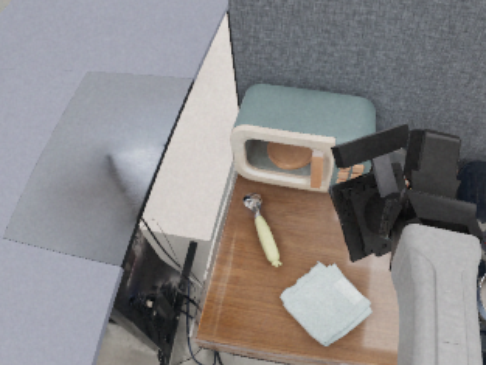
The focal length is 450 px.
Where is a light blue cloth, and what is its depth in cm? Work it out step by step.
Location: (312, 303)
Edge pixels: (301, 276), (350, 330)
Span in the image = sqrt((350 - 301)**2 + (330 - 276)**2) = 73 px
True span ~ 11.8 cm
Distance from the camera = focal length * true span / span in the image = 450 * 11.8 / 73 = 72.7 cm
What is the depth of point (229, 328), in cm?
68.4
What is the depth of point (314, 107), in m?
0.71
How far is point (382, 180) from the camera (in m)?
0.49
